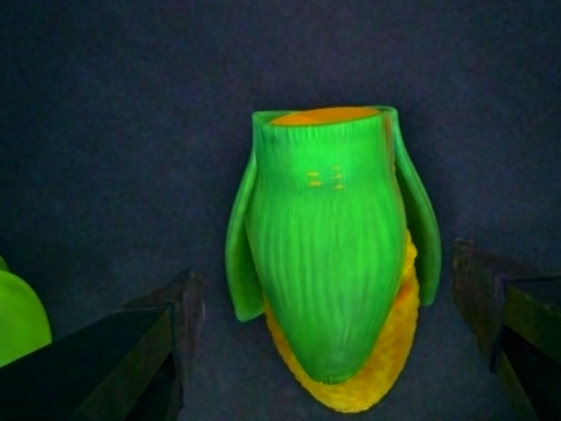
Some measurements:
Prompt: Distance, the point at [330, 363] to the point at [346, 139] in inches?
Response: 1.9 inches

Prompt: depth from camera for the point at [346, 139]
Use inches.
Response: I'd say 4.8 inches.

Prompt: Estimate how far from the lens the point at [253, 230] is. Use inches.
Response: The camera is 5.3 inches from the point at [253, 230].

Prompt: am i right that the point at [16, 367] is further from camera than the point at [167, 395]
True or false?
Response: false

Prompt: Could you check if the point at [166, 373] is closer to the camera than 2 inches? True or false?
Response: false

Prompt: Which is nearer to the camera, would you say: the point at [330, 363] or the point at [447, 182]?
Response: The point at [330, 363] is closest.

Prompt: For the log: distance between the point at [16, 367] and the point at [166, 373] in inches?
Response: 1.5 inches or so.

